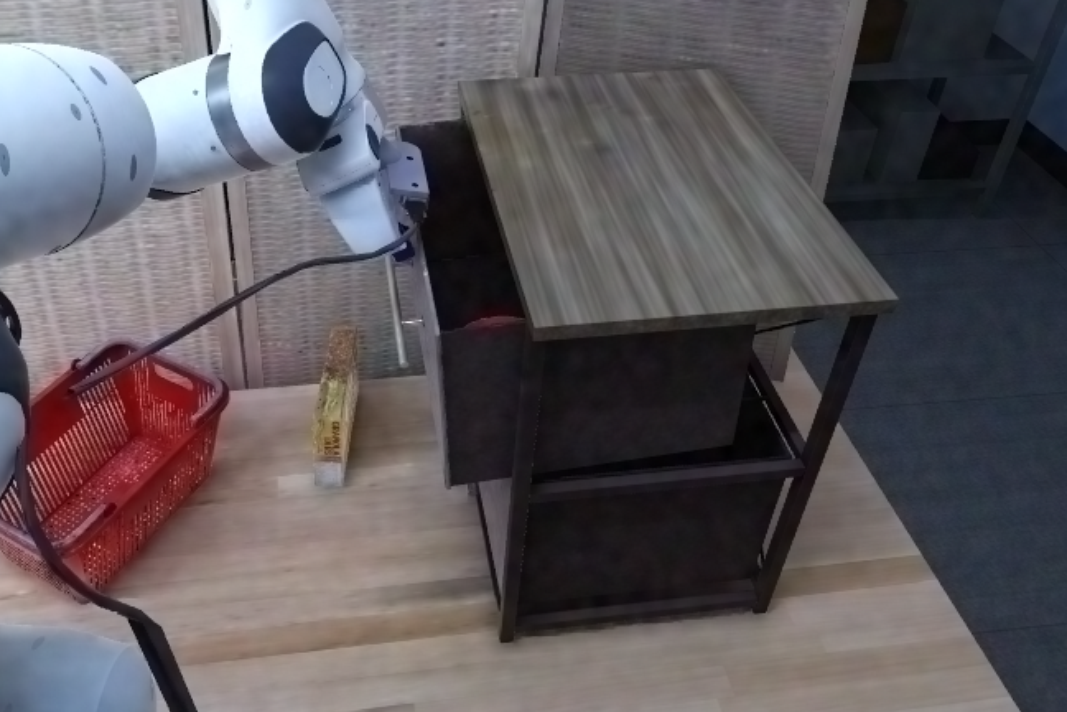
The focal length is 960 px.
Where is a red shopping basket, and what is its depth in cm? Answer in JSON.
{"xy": [50, 412], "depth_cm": 113.6}
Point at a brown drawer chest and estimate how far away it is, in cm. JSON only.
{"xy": [662, 213], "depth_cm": 87.2}
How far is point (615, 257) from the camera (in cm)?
81.8
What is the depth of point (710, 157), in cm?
95.0
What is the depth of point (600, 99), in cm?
104.2
